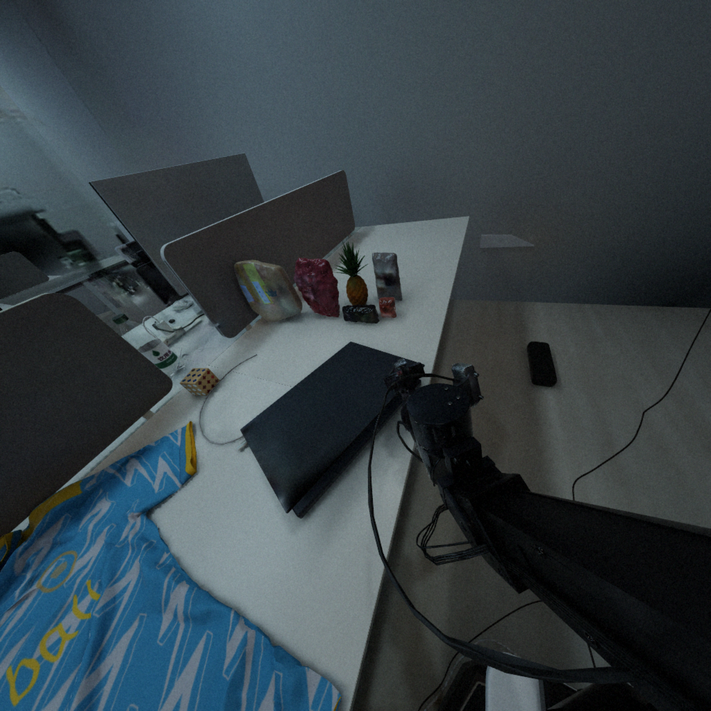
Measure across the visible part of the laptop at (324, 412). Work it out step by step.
True span ~ 35.7 cm
Edges: (267, 478), (380, 350)
Span in the image = sqrt((380 - 267)**2 + (478 - 350)**2) = 171 px
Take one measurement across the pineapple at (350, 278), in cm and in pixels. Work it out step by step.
True span ~ 17.9 cm
Edges: (350, 247), (350, 303)
Span in the image = 303 - 247 = 56 px
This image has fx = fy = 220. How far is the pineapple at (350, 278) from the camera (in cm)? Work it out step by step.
Distance from the camera = focal length * true span / span in the image = 220 * 17.9 / 56 = 70.3 cm
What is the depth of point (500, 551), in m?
0.161
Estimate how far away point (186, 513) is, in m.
0.423
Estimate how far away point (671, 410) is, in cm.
105.8
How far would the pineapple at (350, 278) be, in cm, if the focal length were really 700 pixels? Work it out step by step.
Distance from the camera = focal length * true span / span in the image = 700 * 17.9 / 56 = 223.7 cm
